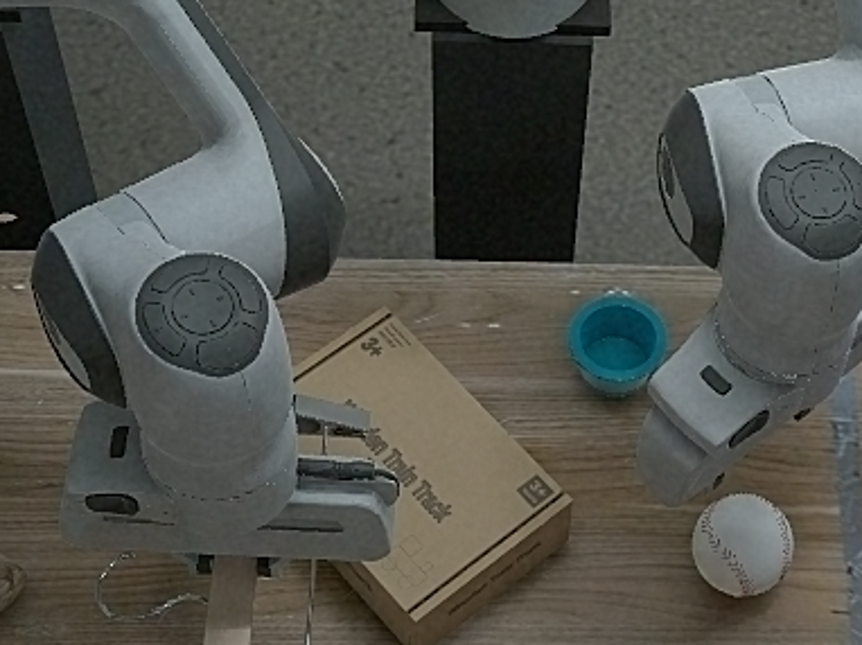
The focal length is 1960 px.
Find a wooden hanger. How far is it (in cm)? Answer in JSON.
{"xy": [233, 605], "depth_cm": 124.1}
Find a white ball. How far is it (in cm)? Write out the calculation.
Location: (752, 535)
Edges: (720, 498), (765, 590)
Size in the image = sqrt((765 - 720)**2 + (590 - 498)**2) = 102 px
True size ~ 7.2 cm
Distance from the camera = focal length * true size / size in the image = 1960 * 7.2 / 102 = 138.4 cm
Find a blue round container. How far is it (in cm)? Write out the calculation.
Location: (608, 334)
Edges: (584, 380), (645, 304)
Size in the image = sqrt((645 - 584)**2 + (380 - 304)**2) = 97 px
True size ~ 7.5 cm
Distance from the camera = focal length * true size / size in the image = 1960 * 7.5 / 97 = 151.5 cm
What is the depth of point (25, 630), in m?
1.36
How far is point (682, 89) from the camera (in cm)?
277.1
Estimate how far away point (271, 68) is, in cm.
272.1
